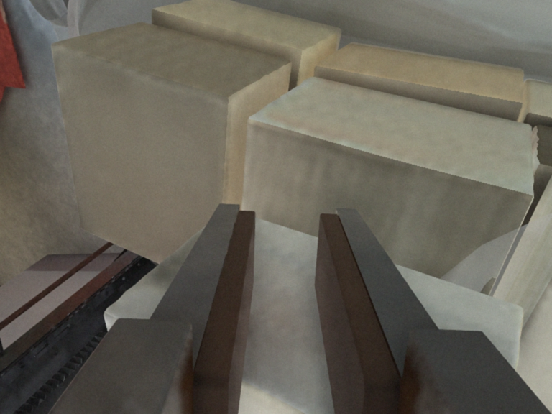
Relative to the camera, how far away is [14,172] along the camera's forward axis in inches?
70.25

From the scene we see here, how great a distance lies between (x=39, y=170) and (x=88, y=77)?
5.761 feet

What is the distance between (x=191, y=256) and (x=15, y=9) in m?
1.637

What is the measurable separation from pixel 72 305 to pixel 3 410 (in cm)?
16.3

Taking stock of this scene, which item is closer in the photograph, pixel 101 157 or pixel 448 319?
pixel 448 319

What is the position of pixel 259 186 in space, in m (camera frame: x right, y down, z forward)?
(-0.005, -0.007, 0.144)

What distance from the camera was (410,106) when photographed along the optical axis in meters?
0.154

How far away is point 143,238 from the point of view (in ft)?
0.614

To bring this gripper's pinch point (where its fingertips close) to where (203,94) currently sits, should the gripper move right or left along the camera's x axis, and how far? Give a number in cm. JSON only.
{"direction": "left", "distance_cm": 2.4}

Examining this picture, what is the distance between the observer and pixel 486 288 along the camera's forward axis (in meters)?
0.126

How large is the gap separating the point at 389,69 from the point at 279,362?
0.129 metres

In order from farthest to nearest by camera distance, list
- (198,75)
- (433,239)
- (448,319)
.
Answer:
(198,75), (433,239), (448,319)

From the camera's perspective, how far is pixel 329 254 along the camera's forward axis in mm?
66

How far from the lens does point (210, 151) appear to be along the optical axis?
150mm

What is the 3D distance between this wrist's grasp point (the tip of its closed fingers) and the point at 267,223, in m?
0.028

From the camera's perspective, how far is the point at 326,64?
17.2 centimetres

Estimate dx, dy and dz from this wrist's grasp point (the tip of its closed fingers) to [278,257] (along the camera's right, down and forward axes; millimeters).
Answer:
(-1, 3, 16)

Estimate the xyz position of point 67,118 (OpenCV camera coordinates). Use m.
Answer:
(-0.079, -0.034, 0.172)

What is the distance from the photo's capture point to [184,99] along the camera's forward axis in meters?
0.144

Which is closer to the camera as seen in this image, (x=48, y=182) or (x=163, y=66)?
(x=163, y=66)

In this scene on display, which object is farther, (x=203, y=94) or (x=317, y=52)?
(x=317, y=52)

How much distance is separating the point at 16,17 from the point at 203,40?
4.967 feet

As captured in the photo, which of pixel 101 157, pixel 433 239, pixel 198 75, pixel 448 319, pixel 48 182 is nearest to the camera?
pixel 448 319

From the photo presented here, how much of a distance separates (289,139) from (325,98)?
0.104 feet

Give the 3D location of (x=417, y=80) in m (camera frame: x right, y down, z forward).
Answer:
(0.050, -0.044, 0.160)

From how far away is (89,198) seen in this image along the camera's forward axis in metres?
0.190

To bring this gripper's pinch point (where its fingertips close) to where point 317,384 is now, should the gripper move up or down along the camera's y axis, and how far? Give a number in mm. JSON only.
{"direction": "down", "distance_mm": 21}
